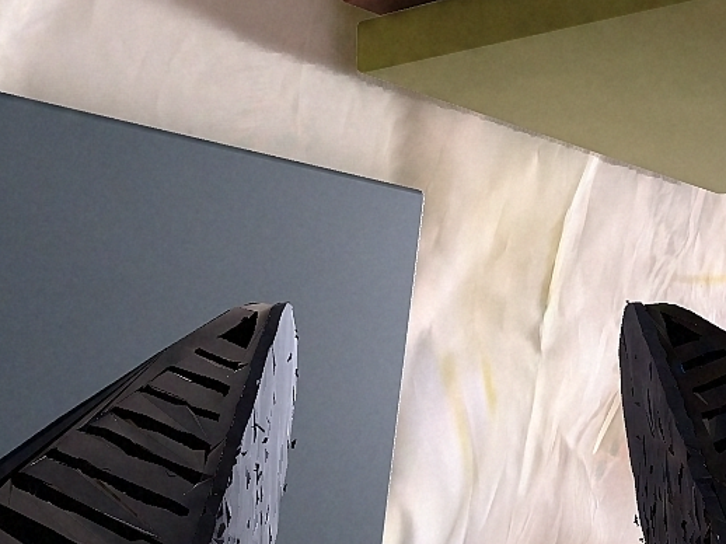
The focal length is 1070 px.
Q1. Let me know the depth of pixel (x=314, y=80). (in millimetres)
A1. ~243mm.

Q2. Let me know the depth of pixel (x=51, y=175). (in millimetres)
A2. ~181mm.

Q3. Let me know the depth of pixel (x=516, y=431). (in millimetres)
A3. ~324mm.

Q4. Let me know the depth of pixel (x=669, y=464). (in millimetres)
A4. ~86mm.

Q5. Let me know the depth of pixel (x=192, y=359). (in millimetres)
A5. ~93mm.

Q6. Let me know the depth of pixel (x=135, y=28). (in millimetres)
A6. ~206mm.

